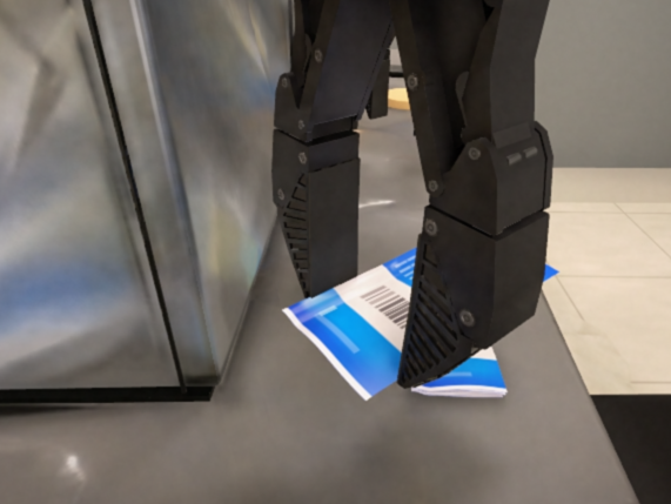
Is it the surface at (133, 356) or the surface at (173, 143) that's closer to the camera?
the surface at (173, 143)
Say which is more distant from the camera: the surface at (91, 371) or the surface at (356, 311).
the surface at (91, 371)
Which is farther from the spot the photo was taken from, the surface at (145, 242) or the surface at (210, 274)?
the surface at (210, 274)
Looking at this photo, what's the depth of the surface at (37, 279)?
23.1 cm
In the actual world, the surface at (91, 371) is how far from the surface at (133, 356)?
3.0 cm
